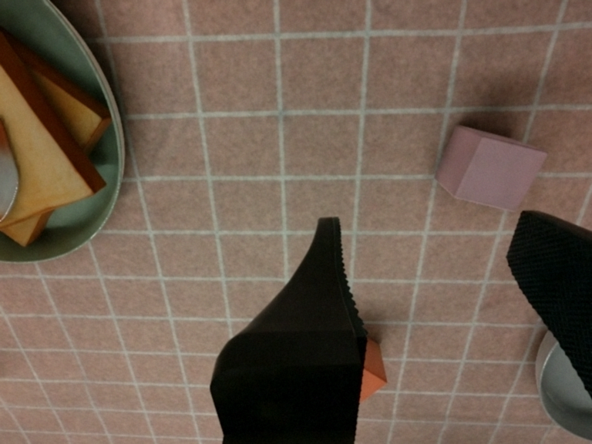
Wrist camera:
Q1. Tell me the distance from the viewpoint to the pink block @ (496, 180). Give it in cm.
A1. 16.7

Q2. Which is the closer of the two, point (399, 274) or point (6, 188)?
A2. point (6, 188)

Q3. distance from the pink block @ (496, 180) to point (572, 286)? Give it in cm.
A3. 8.7

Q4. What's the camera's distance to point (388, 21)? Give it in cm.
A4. 16.8

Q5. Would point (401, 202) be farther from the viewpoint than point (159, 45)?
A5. yes

